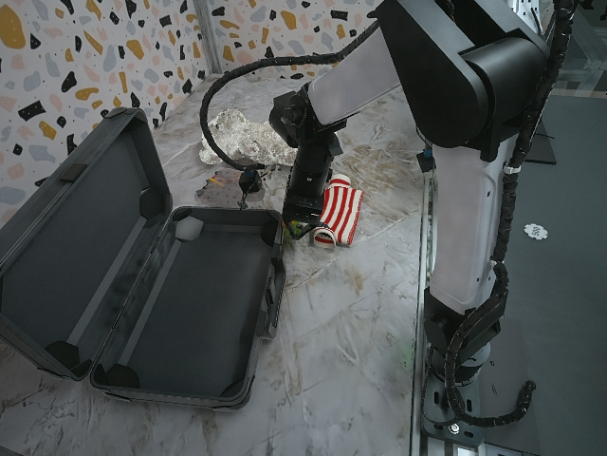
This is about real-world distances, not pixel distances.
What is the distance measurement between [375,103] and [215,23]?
0.61 meters

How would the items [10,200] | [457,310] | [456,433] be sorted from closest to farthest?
[457,310] → [456,433] → [10,200]

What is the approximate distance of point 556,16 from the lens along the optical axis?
0.783 ft

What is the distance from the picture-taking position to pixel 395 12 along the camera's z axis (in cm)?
26.7

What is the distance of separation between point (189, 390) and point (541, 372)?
49.2cm

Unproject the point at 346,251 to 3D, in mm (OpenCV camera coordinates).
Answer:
(81, 43, 665)

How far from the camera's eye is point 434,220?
70.9 centimetres

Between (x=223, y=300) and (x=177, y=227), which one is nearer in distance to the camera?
(x=223, y=300)

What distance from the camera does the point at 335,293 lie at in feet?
1.99

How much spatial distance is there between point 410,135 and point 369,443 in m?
0.71

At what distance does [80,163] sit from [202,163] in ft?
1.49

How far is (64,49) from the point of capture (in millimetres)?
730

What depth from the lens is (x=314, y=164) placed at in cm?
54.7

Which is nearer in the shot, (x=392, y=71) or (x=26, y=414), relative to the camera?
(x=392, y=71)

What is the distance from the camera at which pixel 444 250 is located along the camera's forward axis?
1.233 feet

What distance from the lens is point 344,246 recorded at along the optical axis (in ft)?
2.21

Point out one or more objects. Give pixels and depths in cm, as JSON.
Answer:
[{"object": "poker chip", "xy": [535, 230], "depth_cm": 66.8}, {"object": "dark grey hard case", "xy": [91, 199], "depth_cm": 50.8}]

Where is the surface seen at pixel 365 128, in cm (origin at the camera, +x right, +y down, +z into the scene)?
(16.5, -26.3, 94.6)
